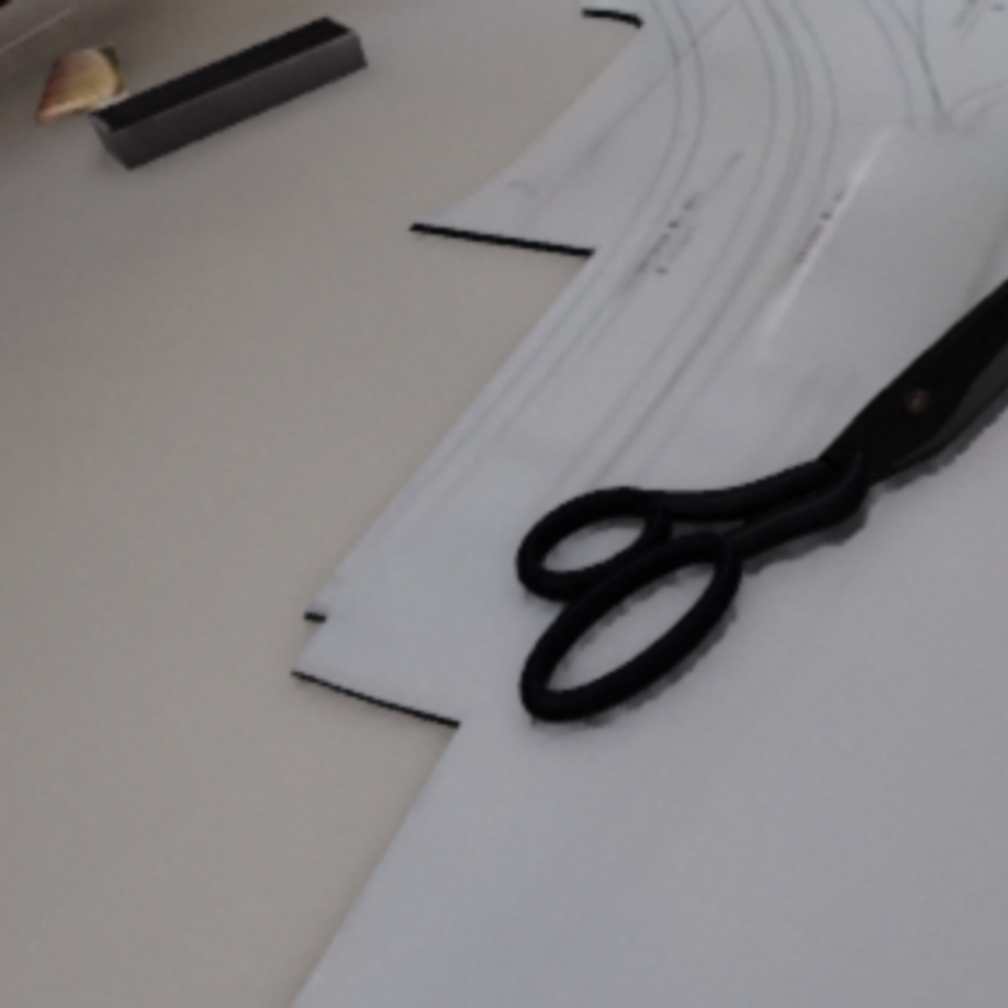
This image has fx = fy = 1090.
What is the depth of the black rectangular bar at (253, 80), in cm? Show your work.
Actual size ~ 16.1 cm
Endpoints: (102, 145), (359, 35)
Size in pixels = sqrt((359 - 102)**2 + (145 - 35)**2) = 280 px
Depth = focal length * actual size / size in pixels = 1090 * 16.1 / 280 = 62.7 cm
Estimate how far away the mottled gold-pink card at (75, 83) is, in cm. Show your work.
Actual size ~ 5.3 cm
Endpoints: (42, 92), (122, 72)
Size in pixels = sqrt((122 - 42)**2 + (92 - 72)**2) = 82 px
Depth = focal length * actual size / size in pixels = 1090 * 5.3 / 82 = 70.5 cm
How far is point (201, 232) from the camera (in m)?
0.55
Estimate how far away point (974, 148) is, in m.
0.48
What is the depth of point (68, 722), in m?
0.34
